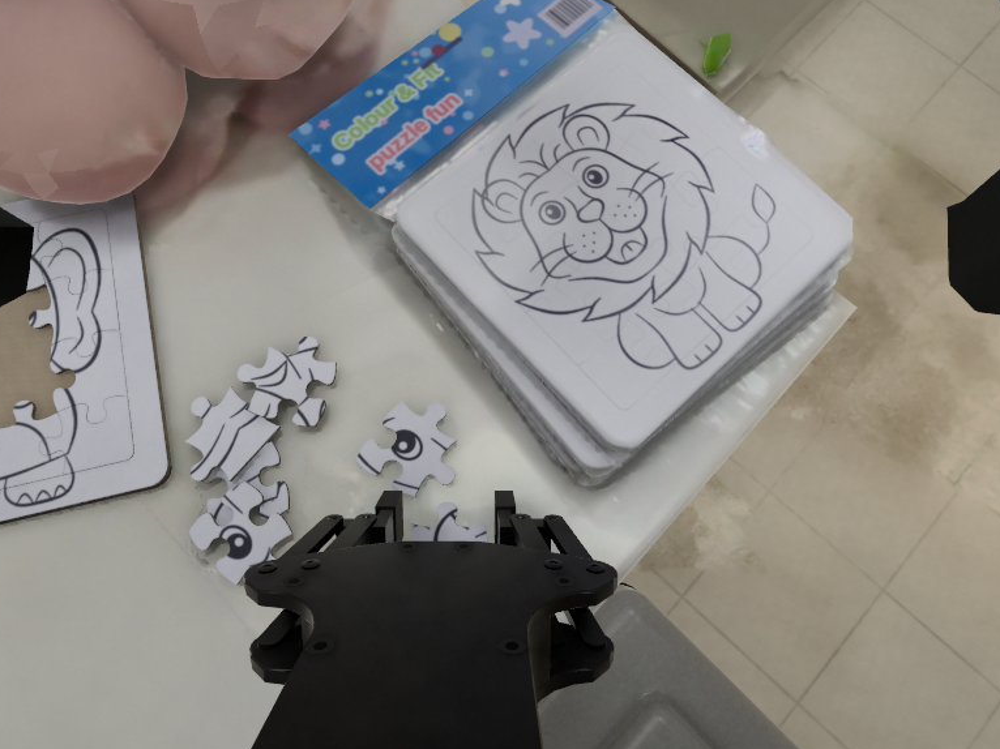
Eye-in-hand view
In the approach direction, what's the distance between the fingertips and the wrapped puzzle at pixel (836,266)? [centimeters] Approx. 3.8 cm.
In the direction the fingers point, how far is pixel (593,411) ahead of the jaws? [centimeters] Approx. 1.2 cm.
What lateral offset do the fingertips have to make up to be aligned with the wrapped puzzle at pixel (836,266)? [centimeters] Right 15.8 cm.
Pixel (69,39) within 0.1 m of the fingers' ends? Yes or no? No.
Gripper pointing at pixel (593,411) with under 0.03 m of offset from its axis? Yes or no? No.
